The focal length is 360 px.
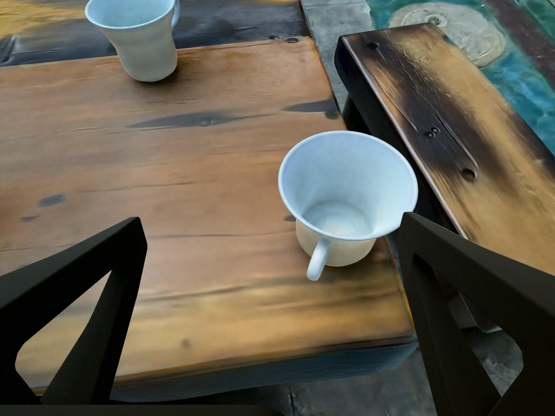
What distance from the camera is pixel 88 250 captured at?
9.0 cm

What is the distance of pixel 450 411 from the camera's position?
0.090 meters

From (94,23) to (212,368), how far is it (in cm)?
32.5

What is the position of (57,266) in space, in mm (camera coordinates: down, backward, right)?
(13, -80, -50)

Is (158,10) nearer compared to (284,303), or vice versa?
(284,303)

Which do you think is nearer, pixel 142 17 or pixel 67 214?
pixel 67 214

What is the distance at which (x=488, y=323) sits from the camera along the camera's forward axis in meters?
0.618

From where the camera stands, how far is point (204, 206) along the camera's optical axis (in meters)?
0.311

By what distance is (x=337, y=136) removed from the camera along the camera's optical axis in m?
0.252

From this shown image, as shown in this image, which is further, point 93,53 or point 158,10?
point 93,53

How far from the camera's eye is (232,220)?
0.302 meters

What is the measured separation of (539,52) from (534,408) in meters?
1.970

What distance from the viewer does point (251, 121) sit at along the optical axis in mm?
370

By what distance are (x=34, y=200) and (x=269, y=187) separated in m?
0.208

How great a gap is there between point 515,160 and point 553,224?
0.498ft

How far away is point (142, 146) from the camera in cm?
35.2

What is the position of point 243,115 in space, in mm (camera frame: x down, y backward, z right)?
(-97, -375, -36)
